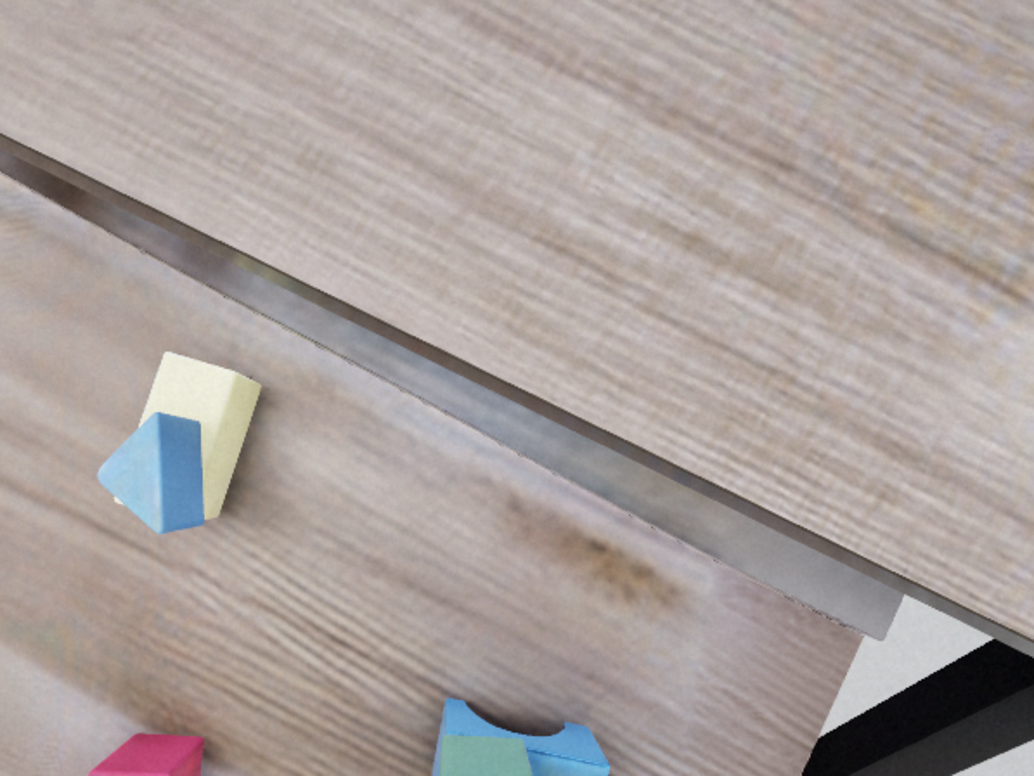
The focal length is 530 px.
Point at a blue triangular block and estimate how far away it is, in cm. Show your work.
Position in the image: (161, 487)
Edge pixels: (148, 417), (152, 528)
Span in pixels = √((152 − 148)² + (528 − 417)²) = 111 px
Physical span ≈ 3.5 cm
Depth = focal length × physical span ÷ span in pixels = 530 × 3.5 ÷ 111 = 16.7 cm
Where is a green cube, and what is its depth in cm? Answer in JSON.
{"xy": [494, 771], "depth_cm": 16.5}
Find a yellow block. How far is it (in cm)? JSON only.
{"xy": [226, 406], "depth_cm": 19.9}
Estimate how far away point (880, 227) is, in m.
0.099
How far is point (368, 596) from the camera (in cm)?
22.2
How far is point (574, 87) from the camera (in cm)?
10.1
